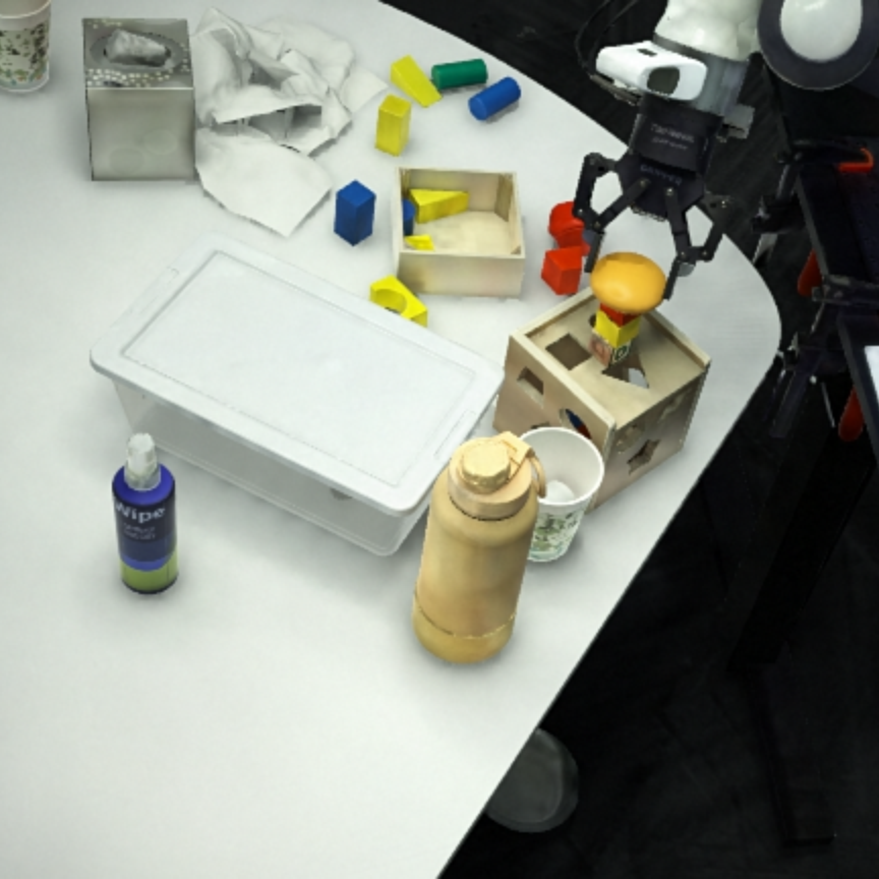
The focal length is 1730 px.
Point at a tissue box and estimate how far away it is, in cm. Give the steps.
Pixel: (157, 106)
Opposite edges: (136, 18), (144, 180)
Apparent size = √((144 − 136)² + (180 − 18)²) = 162 px
Physical size ≈ 16.9 cm
Depth = focal length × physical size / apparent size = 1730 × 16.9 / 162 = 180.5 cm
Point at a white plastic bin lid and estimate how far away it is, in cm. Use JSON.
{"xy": [310, 334], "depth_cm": 161.4}
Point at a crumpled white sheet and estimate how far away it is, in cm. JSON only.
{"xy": [310, 110], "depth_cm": 194.8}
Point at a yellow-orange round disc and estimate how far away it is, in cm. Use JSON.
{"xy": [646, 279], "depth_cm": 157.1}
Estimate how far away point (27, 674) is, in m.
1.474
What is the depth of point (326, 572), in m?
1.595
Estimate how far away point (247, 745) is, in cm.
147.2
